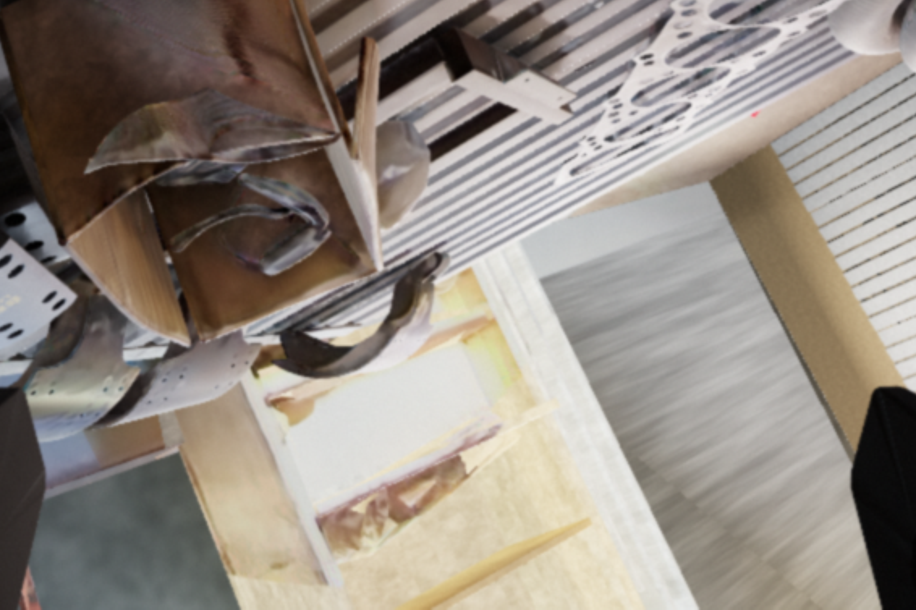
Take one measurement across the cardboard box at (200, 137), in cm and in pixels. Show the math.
Real size ≈ 21.4 cm
Edge pixels: (43, 191), (378, 77)
Apparent size = sqrt((378 - 43)^2 + (191 - 77)^2) = 354 px
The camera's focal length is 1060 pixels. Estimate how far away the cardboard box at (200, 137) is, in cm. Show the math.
Distance = focal length * real size / apparent size = 1060 * 21.4 / 354 = 64.1 cm
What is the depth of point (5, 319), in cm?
83.9
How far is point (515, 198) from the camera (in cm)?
180.8
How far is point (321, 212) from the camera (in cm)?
94.9
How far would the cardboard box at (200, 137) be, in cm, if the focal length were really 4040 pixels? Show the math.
Distance = focal length * real size / apparent size = 4040 * 21.4 / 354 = 244.2 cm
